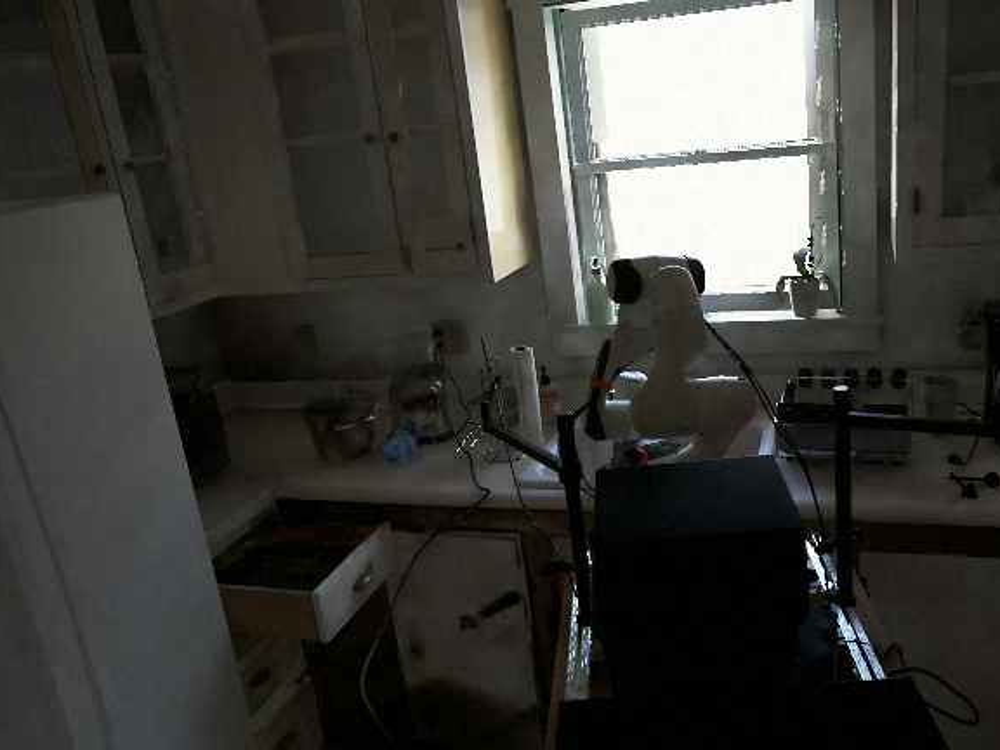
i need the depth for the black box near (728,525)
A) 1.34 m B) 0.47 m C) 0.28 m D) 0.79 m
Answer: A
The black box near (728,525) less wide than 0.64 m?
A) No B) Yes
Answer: B
